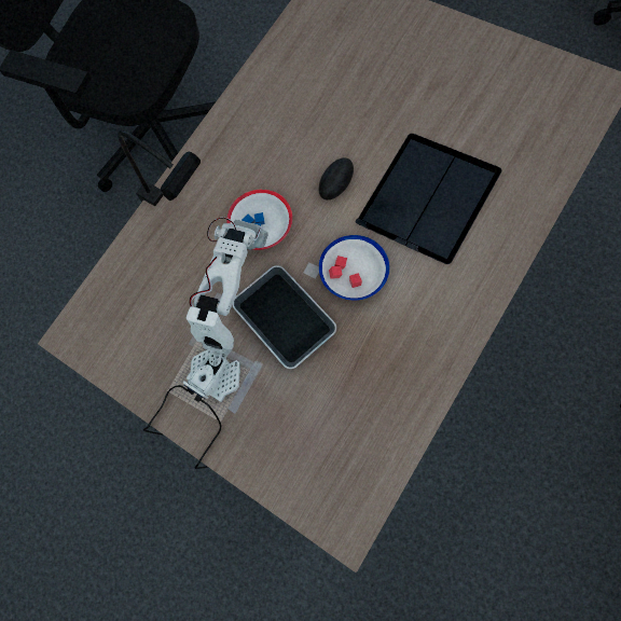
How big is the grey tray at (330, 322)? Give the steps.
True size ≈ 19.3 cm
Edges: (254, 281), (314, 350)
Size in pixels = √((314 - 254)² + (350 - 281)²) = 91 px
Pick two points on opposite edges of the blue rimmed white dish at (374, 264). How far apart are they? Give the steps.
True size ≈ 14.1 cm
Edges: (319, 267), (389, 267)
Size in pixels = 389 - 319 = 70 px
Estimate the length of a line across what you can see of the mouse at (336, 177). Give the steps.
True size ≈ 10.4 cm
Edges: (323, 198), (349, 159)
Size in pixels = √((349 - 323)² + (198 - 159)²) = 47 px
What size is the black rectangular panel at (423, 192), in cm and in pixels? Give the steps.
True size ≈ 21.4 cm
Edges: (386, 172), (474, 221)
Size in pixels = √((474 - 386)² + (221 - 172)²) = 101 px
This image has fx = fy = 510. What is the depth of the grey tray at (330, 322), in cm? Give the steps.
Distance = focal length × true size / size in pixels = 510 × 19.3 / 91 = 108.2 cm
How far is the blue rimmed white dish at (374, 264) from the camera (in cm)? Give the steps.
Distance = focal length × true size / size in pixels = 510 × 14.1 / 70 = 102.7 cm
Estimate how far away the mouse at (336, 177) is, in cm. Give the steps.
Distance = focal length × true size / size in pixels = 510 × 10.4 / 47 = 112.9 cm
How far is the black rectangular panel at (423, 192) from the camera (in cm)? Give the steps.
Distance = focal length × true size / size in pixels = 510 × 21.4 / 101 = 108.1 cm
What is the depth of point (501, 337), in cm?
171.0
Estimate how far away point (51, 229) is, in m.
2.06
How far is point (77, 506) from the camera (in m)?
1.75
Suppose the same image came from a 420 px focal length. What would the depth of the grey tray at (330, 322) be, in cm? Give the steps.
Distance = focal length × true size / size in pixels = 420 × 19.3 / 91 = 89.1 cm
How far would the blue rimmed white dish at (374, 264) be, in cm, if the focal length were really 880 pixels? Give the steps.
Distance = focal length × true size / size in pixels = 880 × 14.1 / 70 = 177.3 cm
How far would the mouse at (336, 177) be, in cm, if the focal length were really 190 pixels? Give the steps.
Distance = focal length × true size / size in pixels = 190 × 10.4 / 47 = 42.0 cm
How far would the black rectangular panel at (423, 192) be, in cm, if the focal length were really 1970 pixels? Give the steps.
Distance = focal length × true size / size in pixels = 1970 × 21.4 / 101 = 417.4 cm
